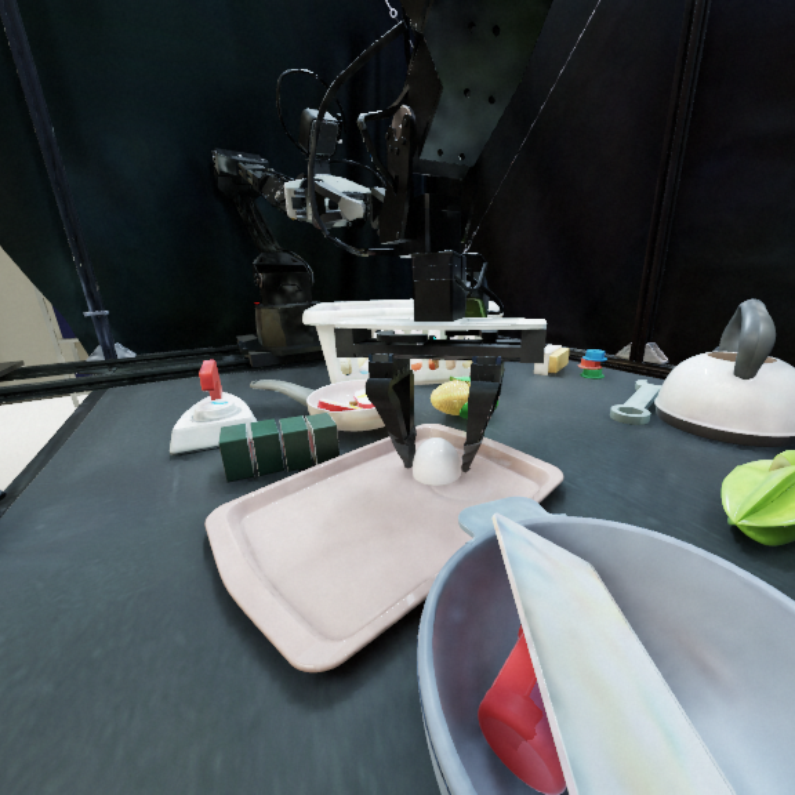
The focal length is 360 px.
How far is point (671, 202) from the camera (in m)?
0.50
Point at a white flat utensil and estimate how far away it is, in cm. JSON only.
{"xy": [619, 696], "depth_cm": 9.1}
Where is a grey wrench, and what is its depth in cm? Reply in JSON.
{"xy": [639, 411], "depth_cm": 39.8}
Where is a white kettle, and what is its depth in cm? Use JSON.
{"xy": [759, 392], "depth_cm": 32.1}
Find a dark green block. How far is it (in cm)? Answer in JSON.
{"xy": [236, 447], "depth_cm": 28.8}
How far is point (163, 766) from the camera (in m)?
0.12
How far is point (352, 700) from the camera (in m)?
0.14
